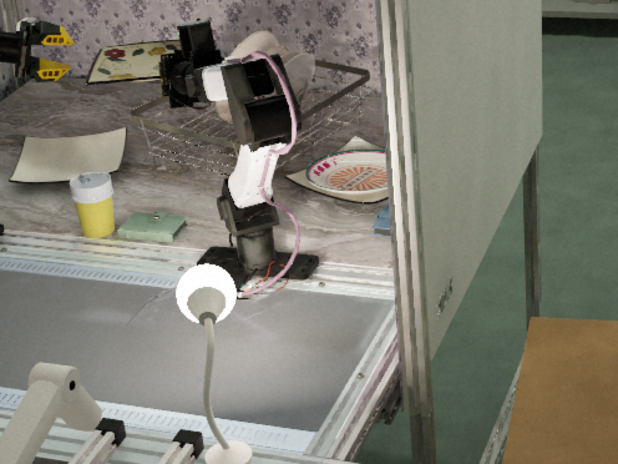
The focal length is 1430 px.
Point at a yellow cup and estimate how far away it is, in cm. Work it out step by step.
Pixel: (99, 215)
Edge pixels: (79, 220), (113, 216)
Size in pixels = sqrt((113 - 79)**2 + (220 - 216)**2) = 34 px
Real size ~ 5.9 cm
Distance from the camera = focal length * real size / size in pixels = 1430 * 5.9 / 34 = 248.1 cm
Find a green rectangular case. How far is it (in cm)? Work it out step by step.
Pixel: (148, 231)
Edge pixels: (123, 223), (185, 229)
Size in pixels = sqrt((185 - 123)**2 + (229 - 223)**2) = 62 px
Real size ~ 11.2 cm
Distance from the camera = focal length * real size / size in pixels = 1430 * 11.2 / 62 = 258.3 cm
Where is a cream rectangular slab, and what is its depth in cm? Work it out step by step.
Pixel: (94, 151)
Edge pixels: (17, 162), (124, 151)
Size in pixels = sqrt((124 - 17)**2 + (162 - 151)**2) = 108 px
Real size ~ 21.3 cm
Distance from the camera = focal length * real size / size in pixels = 1430 * 21.3 / 108 = 282.0 cm
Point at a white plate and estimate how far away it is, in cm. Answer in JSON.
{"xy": [334, 171], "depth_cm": 269.9}
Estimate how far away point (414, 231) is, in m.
2.002
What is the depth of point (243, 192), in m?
2.299
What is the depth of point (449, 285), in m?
2.341
